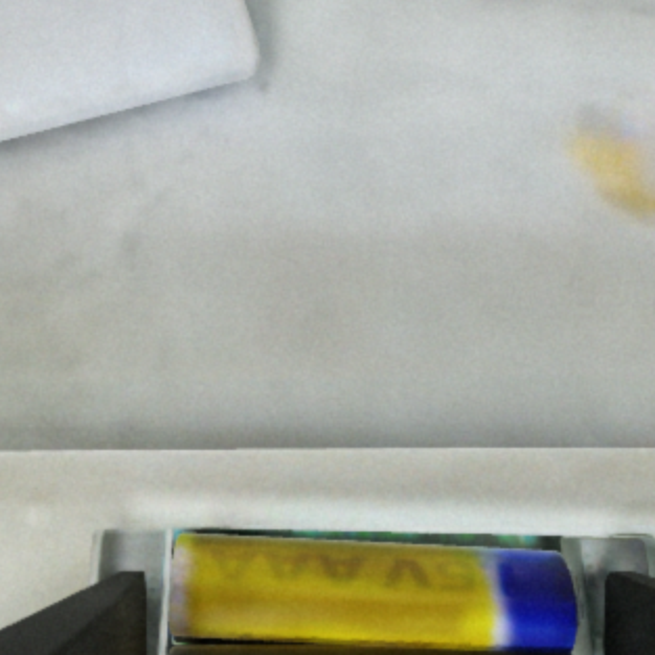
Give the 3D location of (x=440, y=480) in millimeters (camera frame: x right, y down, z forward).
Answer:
(12, 16, 102)

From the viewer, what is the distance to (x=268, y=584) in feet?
0.321

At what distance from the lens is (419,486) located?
10.1cm

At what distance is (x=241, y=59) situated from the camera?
127 millimetres

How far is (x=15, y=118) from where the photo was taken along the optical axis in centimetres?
12.3

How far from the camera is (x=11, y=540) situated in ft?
0.317

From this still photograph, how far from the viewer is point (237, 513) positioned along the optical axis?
0.324 ft

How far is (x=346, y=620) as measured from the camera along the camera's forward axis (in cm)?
9.8

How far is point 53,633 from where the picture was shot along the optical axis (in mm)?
66

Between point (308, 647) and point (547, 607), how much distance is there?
2.6cm

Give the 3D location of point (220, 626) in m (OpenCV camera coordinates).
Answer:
(-0.012, 0.030, 0.098)

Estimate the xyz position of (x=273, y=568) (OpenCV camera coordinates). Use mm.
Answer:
(-6, 25, 99)

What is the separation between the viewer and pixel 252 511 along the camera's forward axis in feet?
0.324
